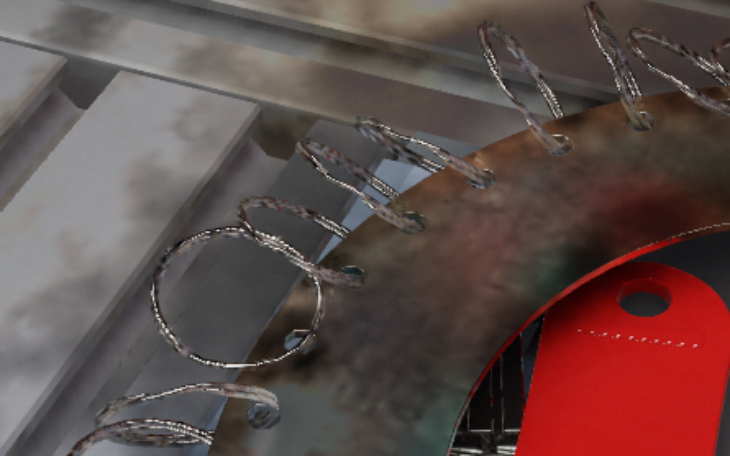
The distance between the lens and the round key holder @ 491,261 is 22.0 cm.
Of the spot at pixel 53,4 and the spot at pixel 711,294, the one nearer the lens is the spot at pixel 711,294.
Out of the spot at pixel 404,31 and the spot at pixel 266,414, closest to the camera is the spot at pixel 266,414.
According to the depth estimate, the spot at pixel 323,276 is 21.7 cm from the camera.
